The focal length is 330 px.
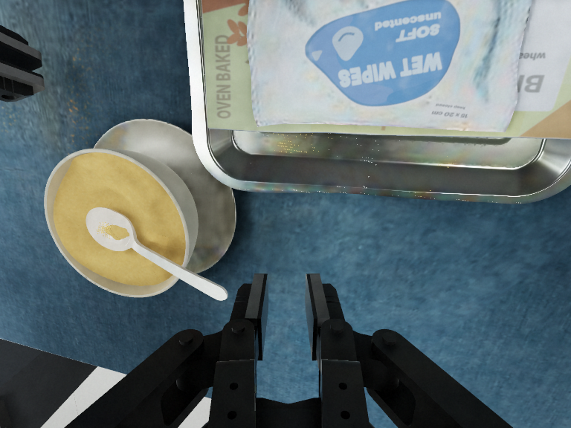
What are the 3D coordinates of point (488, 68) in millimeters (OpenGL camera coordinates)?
(100, 72, -162)

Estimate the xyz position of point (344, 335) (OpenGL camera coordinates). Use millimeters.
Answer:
(22, -45, -122)

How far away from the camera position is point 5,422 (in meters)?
0.484

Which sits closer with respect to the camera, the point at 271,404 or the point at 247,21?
the point at 271,404

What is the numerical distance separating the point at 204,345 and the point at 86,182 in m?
0.185

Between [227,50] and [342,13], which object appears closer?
[342,13]

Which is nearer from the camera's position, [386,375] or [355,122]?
[386,375]

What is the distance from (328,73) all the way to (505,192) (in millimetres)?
143

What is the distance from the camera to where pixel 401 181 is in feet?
0.757

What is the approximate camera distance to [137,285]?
0.889 feet

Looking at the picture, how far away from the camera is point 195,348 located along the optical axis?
116 mm

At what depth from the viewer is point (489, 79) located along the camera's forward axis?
16.4cm

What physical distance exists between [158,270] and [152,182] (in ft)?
0.242

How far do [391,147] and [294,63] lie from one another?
9.6cm

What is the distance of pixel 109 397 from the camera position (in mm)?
98

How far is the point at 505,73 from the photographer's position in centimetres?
16.1

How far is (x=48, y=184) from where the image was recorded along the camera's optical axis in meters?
0.239
